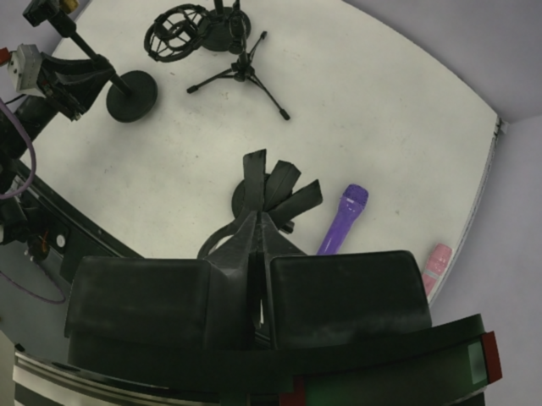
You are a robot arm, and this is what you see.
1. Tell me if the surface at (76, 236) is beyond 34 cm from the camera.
yes
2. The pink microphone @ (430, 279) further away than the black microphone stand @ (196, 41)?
yes
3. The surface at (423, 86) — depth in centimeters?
about 47.7 cm
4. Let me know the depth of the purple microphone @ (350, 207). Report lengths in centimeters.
about 43.1 cm
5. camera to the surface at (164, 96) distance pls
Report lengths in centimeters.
about 46.5 cm
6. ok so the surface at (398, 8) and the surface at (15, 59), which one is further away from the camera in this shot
the surface at (398, 8)
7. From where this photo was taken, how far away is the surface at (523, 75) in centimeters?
about 32.9 cm
